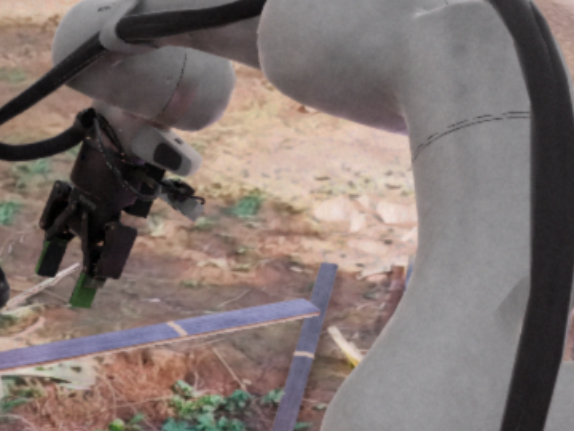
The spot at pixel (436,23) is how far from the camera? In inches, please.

About 31.5 in.

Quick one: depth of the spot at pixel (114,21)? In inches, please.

About 42.8 in.

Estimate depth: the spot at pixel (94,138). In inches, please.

About 51.4 in.

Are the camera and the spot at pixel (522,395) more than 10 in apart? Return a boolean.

True

